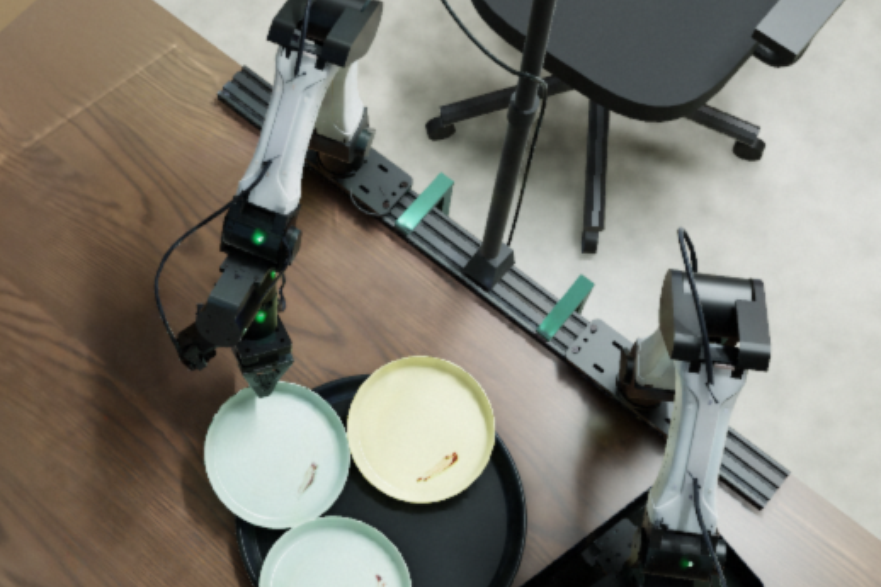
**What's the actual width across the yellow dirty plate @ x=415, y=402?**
0.19m

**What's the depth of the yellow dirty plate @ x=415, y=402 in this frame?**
1.78m

